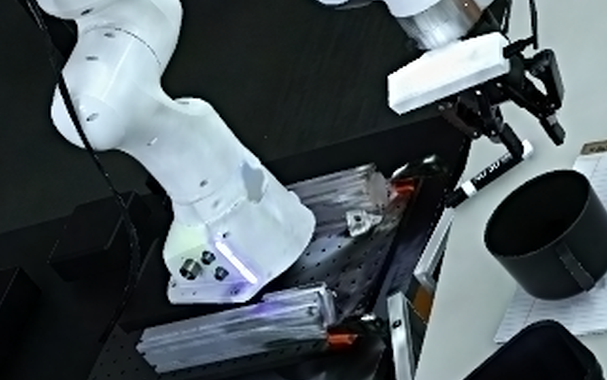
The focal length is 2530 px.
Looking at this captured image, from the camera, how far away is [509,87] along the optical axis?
8.553 feet

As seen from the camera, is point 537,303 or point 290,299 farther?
point 290,299

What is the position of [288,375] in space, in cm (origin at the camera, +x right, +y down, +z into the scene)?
(-1.9, 23.1, 314.7)

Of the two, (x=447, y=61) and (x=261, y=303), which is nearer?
(x=447, y=61)

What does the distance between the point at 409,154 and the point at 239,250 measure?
0.327 metres

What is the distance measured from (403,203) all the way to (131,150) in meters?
0.393

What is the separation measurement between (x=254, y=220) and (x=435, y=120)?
1.177 feet

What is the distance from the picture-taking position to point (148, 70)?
3.026 m

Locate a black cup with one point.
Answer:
(564, 250)

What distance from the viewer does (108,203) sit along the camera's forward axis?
362.3 cm

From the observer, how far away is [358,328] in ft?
10.034

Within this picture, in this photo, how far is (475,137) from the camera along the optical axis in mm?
2664

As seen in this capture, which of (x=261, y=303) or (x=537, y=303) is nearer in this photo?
(x=537, y=303)

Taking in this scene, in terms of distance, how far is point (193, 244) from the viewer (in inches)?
125.15

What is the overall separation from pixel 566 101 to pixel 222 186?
0.443 meters

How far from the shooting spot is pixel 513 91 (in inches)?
102.71

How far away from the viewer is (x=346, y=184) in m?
3.262

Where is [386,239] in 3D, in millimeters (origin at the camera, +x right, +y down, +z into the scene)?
(105, 62, 3216)
